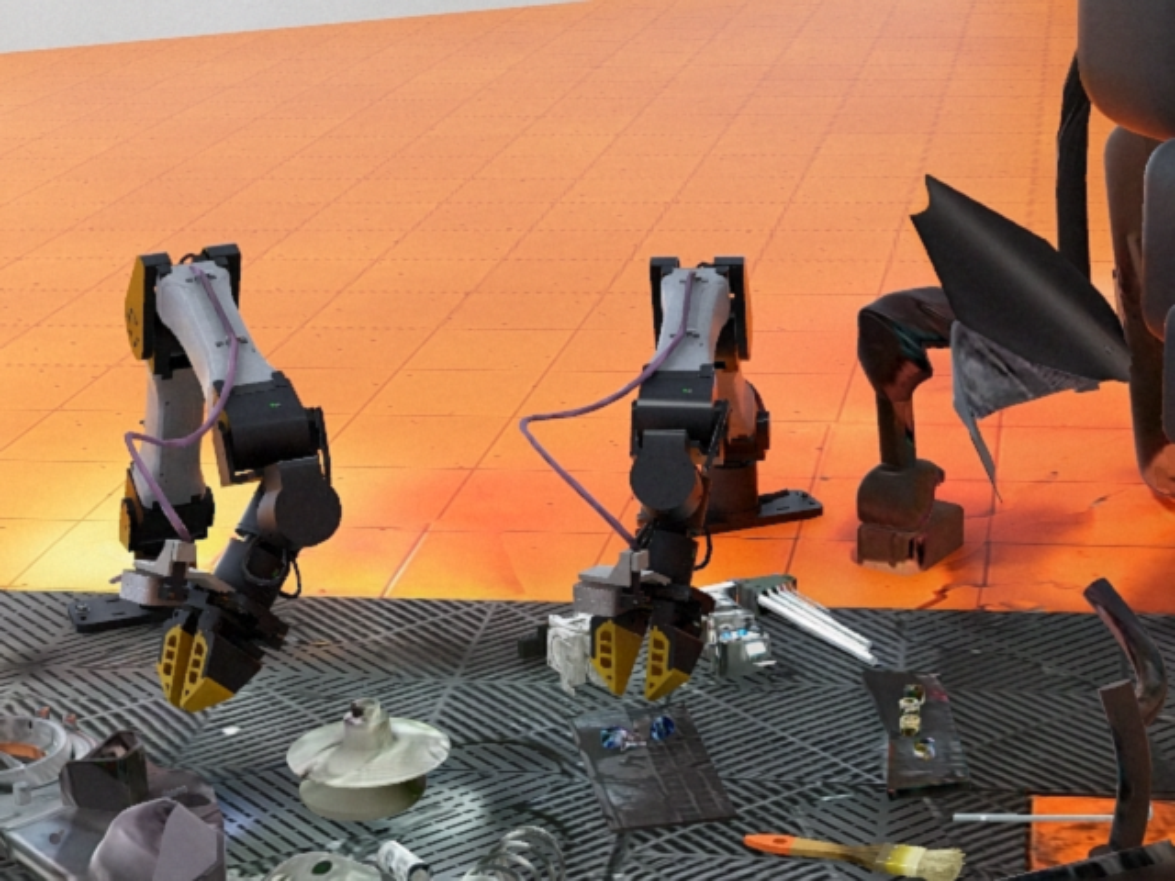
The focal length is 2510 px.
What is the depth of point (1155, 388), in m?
2.565
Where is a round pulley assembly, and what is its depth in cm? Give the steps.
Position in the image: (373, 780)
Edges: (306, 805), (428, 723)
Size in pixels = √((428 - 306)² + (805 - 723)²) = 147 px
Physical size ≈ 12.4 cm
Distance = focal length × physical size / size in pixels = 2510 × 12.4 / 147 = 211.7 cm
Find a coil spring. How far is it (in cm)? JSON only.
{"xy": [546, 837], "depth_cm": 192.1}
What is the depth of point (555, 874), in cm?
190.9
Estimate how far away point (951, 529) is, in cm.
262.2
